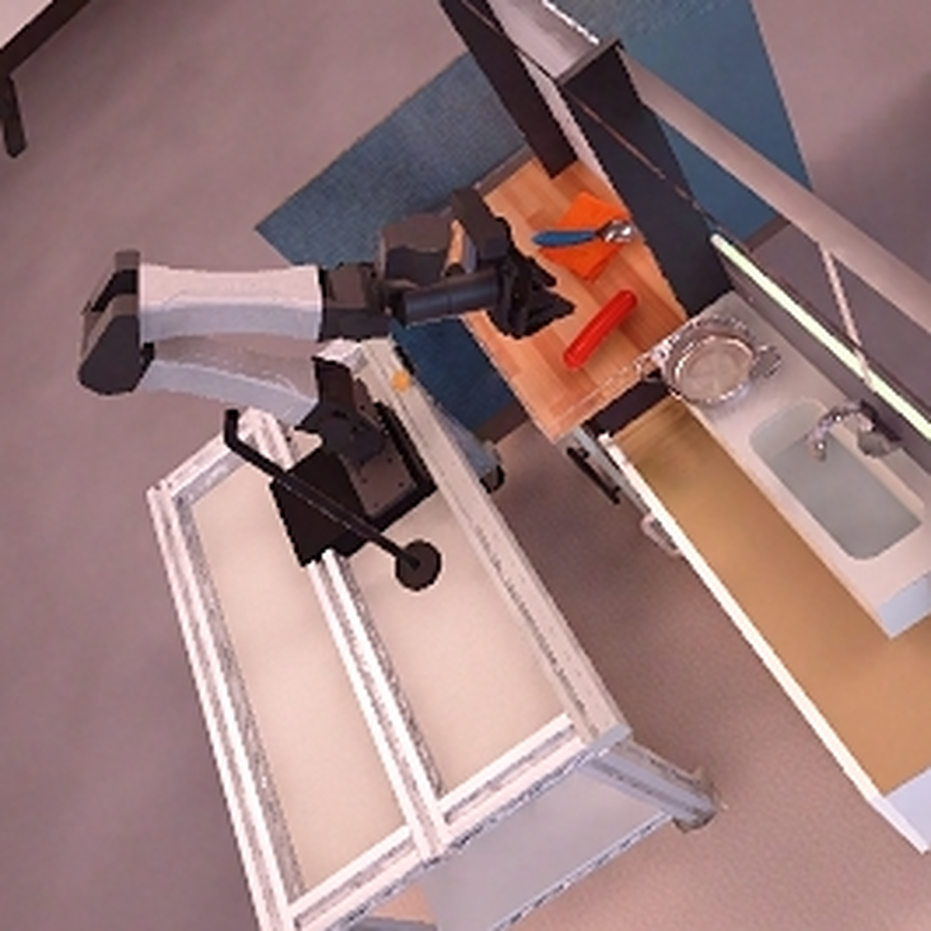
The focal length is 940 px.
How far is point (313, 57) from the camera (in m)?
2.75
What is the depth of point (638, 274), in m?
1.11
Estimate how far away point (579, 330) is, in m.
1.12
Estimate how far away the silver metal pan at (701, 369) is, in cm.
94.0
